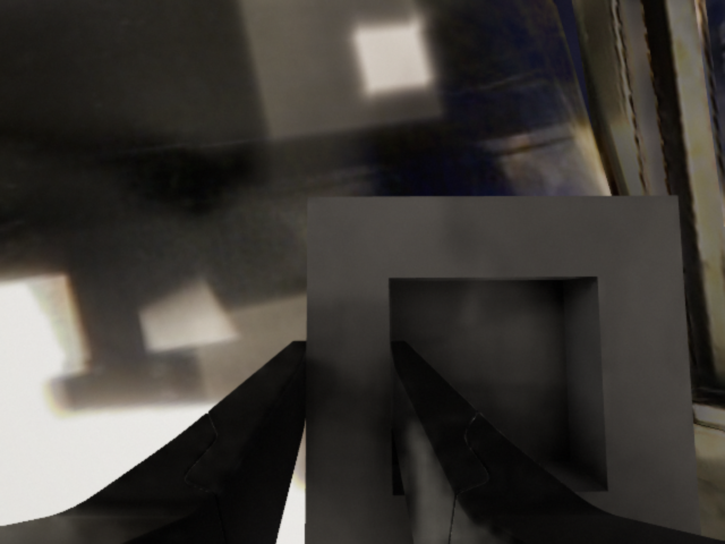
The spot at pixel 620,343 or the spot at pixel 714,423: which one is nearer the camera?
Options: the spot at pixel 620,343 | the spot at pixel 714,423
the spot at pixel 620,343
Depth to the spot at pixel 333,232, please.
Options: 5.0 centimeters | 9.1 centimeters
9.1 centimeters
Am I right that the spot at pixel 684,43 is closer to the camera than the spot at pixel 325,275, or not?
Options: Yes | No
No
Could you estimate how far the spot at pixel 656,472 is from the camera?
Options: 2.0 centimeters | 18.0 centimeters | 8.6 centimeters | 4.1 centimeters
8.6 centimeters
